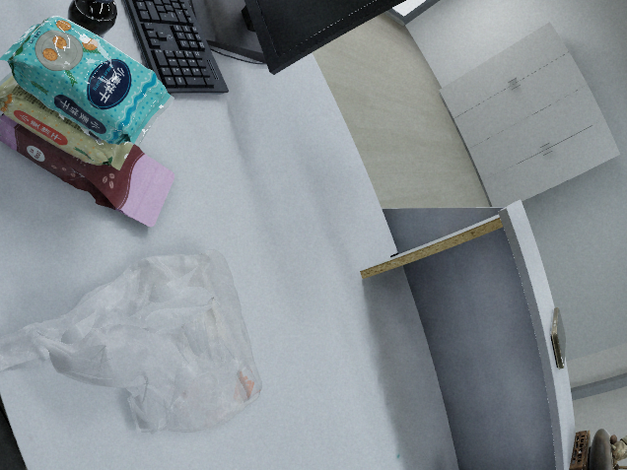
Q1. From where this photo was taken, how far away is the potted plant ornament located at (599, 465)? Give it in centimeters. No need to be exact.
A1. 51

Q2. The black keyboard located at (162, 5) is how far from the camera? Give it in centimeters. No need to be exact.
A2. 57

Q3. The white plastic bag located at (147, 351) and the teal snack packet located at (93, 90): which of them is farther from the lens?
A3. white plastic bag

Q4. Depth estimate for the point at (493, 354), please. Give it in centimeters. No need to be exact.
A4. 76

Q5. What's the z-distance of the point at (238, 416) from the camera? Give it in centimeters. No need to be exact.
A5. 45

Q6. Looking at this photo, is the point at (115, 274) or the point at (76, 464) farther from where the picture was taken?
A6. point at (115, 274)

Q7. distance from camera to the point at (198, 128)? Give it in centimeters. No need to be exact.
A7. 56

